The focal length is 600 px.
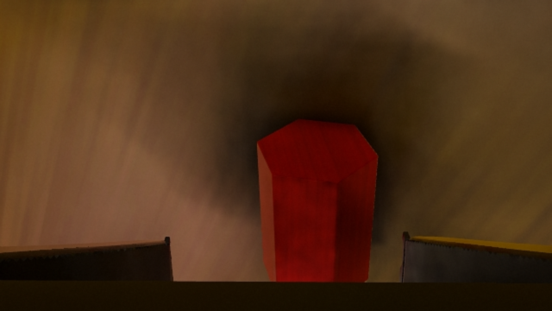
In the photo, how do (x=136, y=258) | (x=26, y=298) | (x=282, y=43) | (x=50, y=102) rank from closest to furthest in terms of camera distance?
(x=26, y=298)
(x=136, y=258)
(x=282, y=43)
(x=50, y=102)

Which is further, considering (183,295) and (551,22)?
(551,22)

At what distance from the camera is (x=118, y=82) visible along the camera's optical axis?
11.5cm

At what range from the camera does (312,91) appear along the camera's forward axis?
0.105m

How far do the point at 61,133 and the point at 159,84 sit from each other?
28mm

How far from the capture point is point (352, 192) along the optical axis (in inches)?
3.75

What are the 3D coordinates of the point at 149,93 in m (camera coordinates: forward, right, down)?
(0.114, -0.024, -0.012)

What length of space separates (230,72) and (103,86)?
0.027m

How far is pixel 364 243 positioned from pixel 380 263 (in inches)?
0.75

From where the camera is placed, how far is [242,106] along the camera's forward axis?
0.110 m

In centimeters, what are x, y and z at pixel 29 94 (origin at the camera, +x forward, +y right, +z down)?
(12.2, -5.0, -1.2)

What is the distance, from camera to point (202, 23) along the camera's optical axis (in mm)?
103

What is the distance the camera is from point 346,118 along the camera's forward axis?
10.6 cm

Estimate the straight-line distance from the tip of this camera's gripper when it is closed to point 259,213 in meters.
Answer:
0.020

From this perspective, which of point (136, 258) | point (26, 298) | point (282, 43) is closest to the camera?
point (26, 298)

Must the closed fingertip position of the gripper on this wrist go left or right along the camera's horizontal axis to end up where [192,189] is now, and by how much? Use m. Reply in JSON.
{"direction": "left", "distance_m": 0.019}

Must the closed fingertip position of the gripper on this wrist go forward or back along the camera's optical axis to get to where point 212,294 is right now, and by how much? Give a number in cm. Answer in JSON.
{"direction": "back", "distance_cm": 8.0}

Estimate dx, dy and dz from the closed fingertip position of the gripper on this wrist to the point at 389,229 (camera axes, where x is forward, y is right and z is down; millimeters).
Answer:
(10, 21, -7)

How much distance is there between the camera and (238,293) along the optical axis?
2.7cm

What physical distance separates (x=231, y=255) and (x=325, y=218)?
0.043 meters

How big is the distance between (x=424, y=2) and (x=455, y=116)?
0.067ft

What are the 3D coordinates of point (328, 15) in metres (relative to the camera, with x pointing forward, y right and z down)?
(0.096, 0.008, -0.023)

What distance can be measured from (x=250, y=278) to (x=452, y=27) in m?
0.072

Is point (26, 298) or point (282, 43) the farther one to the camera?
point (282, 43)

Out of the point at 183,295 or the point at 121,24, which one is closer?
the point at 183,295

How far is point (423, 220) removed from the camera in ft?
0.373

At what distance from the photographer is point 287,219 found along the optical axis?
0.320ft
